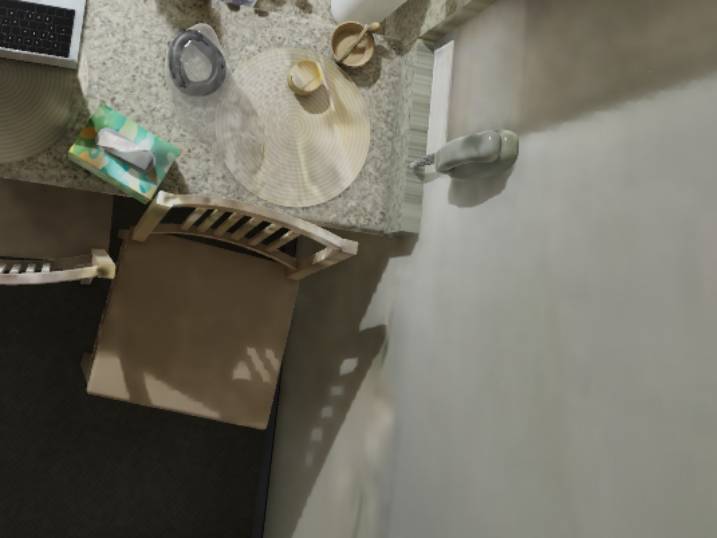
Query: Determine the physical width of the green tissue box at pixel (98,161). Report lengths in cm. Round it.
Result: 19 centimetres.
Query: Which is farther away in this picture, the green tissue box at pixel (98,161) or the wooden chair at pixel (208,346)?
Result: The wooden chair.
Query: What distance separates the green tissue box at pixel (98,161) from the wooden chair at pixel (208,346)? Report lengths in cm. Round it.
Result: 63 centimetres.
